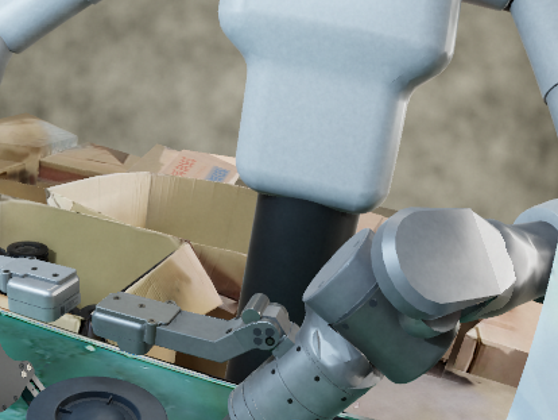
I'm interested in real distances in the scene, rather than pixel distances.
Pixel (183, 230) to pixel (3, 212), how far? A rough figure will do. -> Straight line: 0.7 metres.
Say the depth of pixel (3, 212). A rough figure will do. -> Roughly 1.3 metres from the viewpoint.
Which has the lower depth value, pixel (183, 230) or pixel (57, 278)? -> Pixel (57, 278), by the look of it.
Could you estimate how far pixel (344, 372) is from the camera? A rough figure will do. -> Around 0.3 metres.
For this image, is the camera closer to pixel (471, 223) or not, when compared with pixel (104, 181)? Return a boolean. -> True
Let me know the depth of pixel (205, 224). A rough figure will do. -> Roughly 1.8 metres.
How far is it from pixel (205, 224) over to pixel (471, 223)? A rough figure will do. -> Looks like 1.6 metres.
